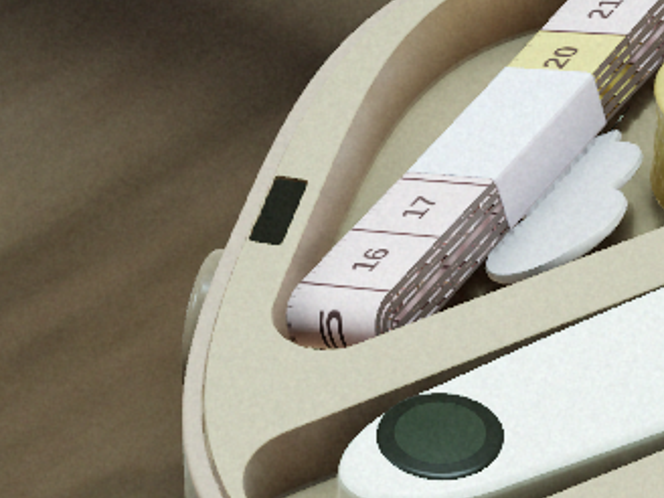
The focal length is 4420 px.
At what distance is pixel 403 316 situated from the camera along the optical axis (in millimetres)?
434

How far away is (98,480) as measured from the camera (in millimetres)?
475

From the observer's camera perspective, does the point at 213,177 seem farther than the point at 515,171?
Yes

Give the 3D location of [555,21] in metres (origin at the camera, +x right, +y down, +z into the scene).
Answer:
(0.024, -0.024, 0.470)

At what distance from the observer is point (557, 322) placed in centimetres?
42.8

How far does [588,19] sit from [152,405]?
0.064 m

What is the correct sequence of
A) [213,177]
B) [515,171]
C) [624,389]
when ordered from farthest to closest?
[213,177] > [515,171] > [624,389]

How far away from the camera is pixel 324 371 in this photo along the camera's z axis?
16.63 inches

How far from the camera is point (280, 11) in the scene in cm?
54.0

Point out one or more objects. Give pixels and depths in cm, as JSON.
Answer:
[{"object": "folded tape measure", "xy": [598, 27], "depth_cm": 46.7}, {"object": "white scalloped disc", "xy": [579, 219], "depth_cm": 44.1}]

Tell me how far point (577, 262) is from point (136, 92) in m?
0.106

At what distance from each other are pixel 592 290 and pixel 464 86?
0.048 metres

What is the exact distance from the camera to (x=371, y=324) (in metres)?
0.430

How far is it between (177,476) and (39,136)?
62mm

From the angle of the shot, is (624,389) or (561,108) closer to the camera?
(624,389)

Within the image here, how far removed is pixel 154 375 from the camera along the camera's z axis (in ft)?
1.601

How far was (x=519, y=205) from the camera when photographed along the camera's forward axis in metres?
0.449

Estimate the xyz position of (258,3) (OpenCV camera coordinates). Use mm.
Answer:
(-9, -30, 541)
